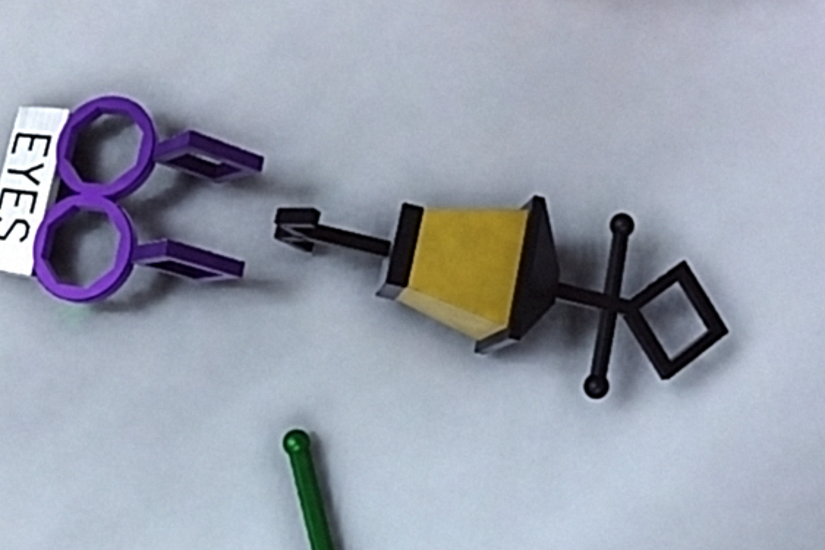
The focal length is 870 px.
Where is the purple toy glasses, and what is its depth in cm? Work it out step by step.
Pixel: (22, 210)
Opposite edges: (104, 299), (147, 114)
Apparent size = sqrt((147 - 104)^2 + (299 - 114)^2) = 190 px
Actual size ≈ 3.6 cm
Distance = focal length * actual size / apparent size = 870 * 3.6 / 190 = 16.5 cm
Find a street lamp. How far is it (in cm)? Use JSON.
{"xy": [503, 254], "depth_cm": 15.1}
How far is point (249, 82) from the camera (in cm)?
17.8
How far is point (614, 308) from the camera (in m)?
0.160
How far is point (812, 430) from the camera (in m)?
0.176
